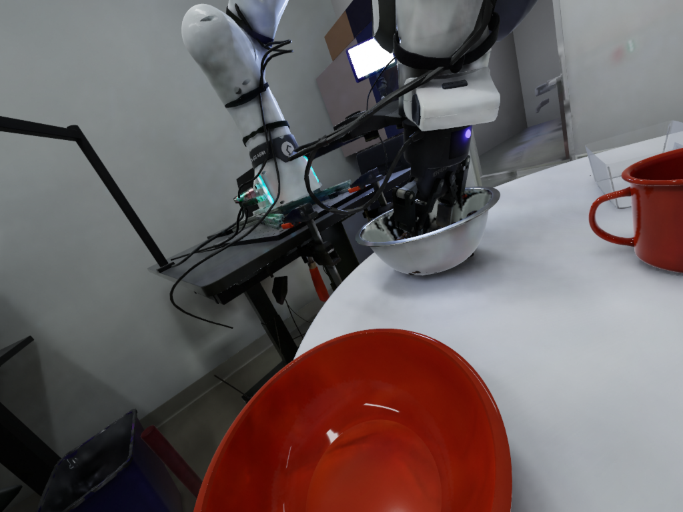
A straight line from point (x=176, y=190) to the dark red cylinder located at (x=185, y=475) would be 128.9 cm long.
Of the two, the red cup located at (x=658, y=212) and the dark red cylinder located at (x=185, y=475), the farther is the dark red cylinder.
The distance between the camera and point (x=655, y=265) comes out to 23.0 cm.
Between point (x=251, y=30) and point (x=165, y=244), the one more in the foreground is point (x=251, y=30).
Point (x=606, y=454) has a depth from the camera of 13.8 cm.
Point (x=35, y=302) sits 120.3 cm from the camera.
A string stretched from the red cup located at (x=658, y=212) to point (x=251, y=30) would measure 73.2 cm.
